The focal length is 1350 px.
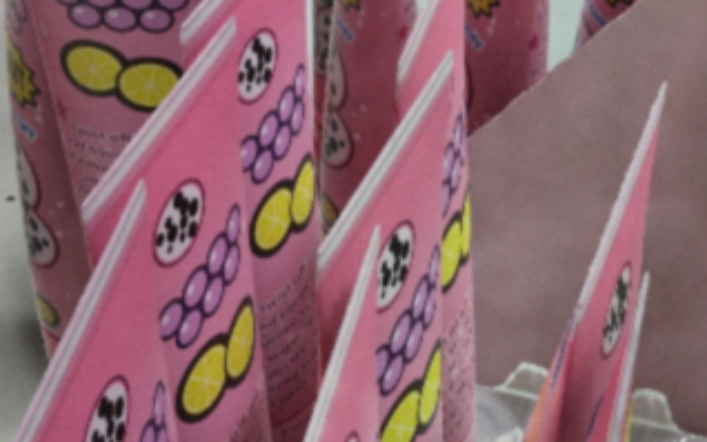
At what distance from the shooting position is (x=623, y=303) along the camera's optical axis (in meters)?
0.158

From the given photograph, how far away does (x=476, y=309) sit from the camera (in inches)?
12.37

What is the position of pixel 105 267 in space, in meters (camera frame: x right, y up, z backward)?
(-0.025, -0.005, -0.136)

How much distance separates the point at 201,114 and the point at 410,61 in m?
0.026

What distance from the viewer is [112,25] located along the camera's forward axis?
0.765 ft

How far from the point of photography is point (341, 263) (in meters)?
0.145

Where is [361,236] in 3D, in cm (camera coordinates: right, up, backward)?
(0.1, -0.2, -14.9)

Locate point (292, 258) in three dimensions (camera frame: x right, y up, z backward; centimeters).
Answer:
(-1.0, -0.6, -21.0)

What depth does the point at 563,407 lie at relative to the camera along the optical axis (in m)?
0.145

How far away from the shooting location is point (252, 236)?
19.8 centimetres

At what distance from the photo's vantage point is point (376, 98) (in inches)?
12.03

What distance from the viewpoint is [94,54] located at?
237mm

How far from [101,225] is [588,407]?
58 millimetres

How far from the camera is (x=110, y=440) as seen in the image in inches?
5.56

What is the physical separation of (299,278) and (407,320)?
4.9 centimetres

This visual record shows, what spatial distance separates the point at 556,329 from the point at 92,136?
0.396 feet
